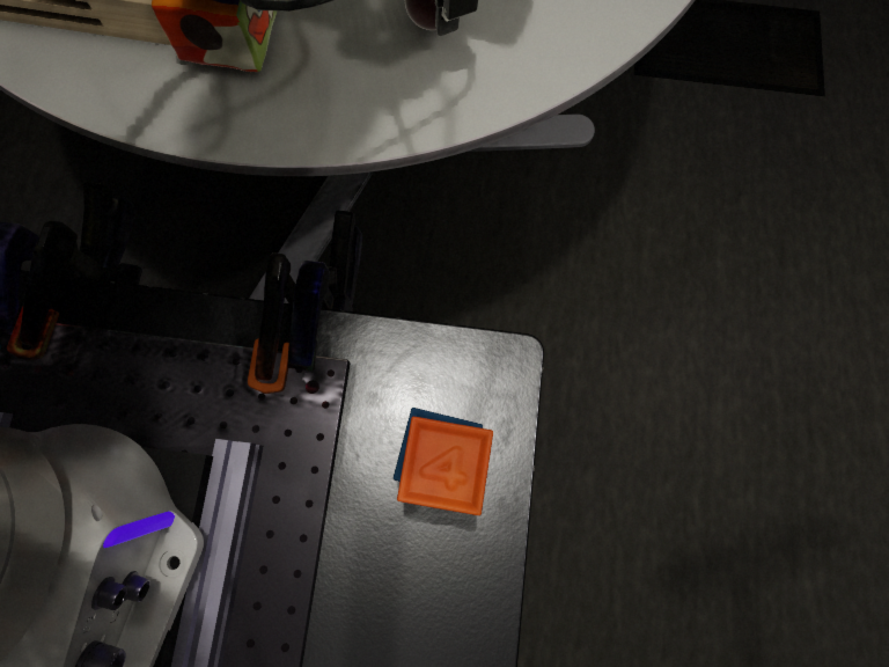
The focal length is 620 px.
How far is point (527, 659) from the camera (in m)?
1.134
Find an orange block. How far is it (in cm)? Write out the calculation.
Location: (449, 476)
Opposite edges: (438, 508), (453, 423)
Size in the image = √((453 - 438)² + (508 - 423)²) = 86 px
Physical size ≈ 5.3 cm
Depth = focal length × physical size / size in the image = 620 × 5.3 / 86 = 38.2 cm
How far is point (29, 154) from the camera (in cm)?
138.0
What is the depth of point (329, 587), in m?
0.473
